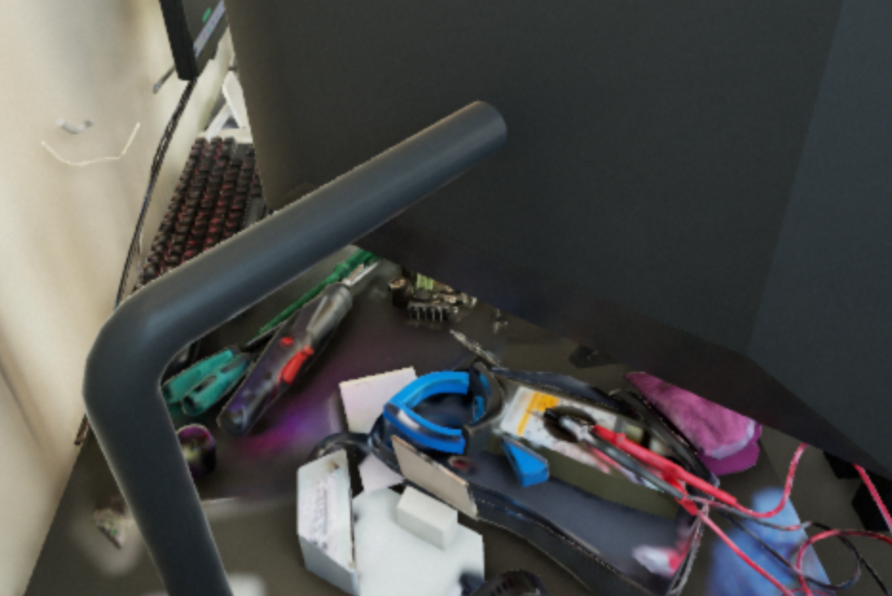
Q: Work out how far the cordless screwdriver located at column 244, row 409 is from the teal screwdriver located at column 171, row 393. Use inches.
A: 3 inches
Q: Between the white wedge-shaped block located at column 330, row 485 and the multimeter located at column 615, row 462, how far is it in inches?
A: 9 inches
Q: Wider than 0.98 inches? I mean the white wedge-shaped block. Return a boolean.
A: true
Q: What is the depth value of the cordless screwdriver located at column 244, row 409 in inches?
A: 27 inches
Q: need width of the cordless screwdriver located at column 244, row 409
Use inches.
A: 2 inches
Q: Need to know the nearer one: the multimeter located at column 615, row 462 or the teal screwdriver located at column 171, row 393.
A: the multimeter
